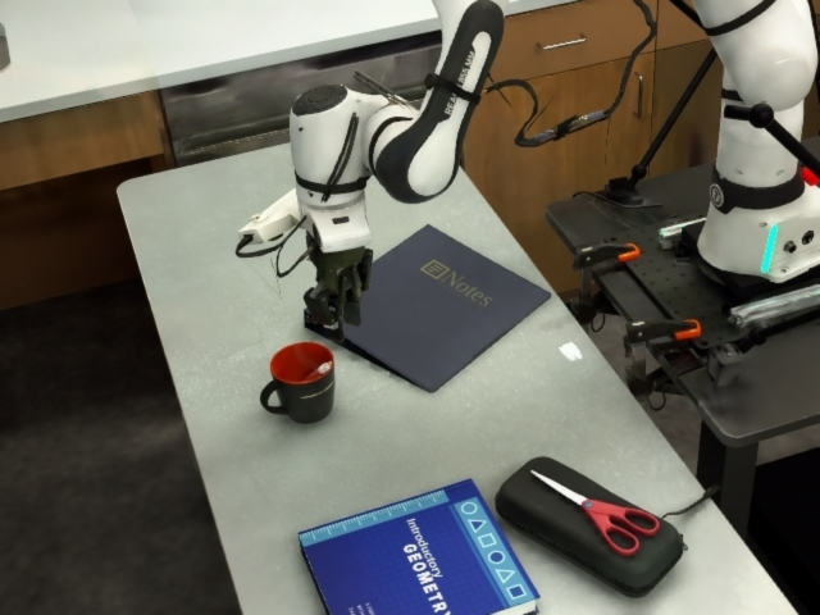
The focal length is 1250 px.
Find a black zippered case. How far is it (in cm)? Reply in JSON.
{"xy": [583, 550], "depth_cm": 149.6}
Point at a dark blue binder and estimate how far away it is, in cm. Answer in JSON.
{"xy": [449, 296], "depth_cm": 195.9}
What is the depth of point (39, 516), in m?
2.718
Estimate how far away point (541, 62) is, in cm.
266.7
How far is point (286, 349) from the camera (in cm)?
177.9
